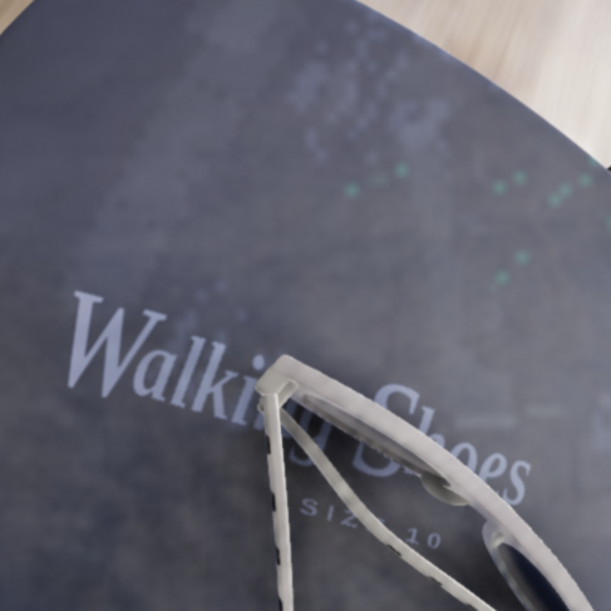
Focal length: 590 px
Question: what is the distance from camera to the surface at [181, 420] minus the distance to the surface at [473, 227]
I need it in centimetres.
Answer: Around -2.7 cm.

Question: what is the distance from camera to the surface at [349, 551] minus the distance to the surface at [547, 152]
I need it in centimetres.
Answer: Around -4.1 cm.

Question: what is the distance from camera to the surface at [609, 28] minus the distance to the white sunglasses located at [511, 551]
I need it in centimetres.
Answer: Around 94.7 cm.

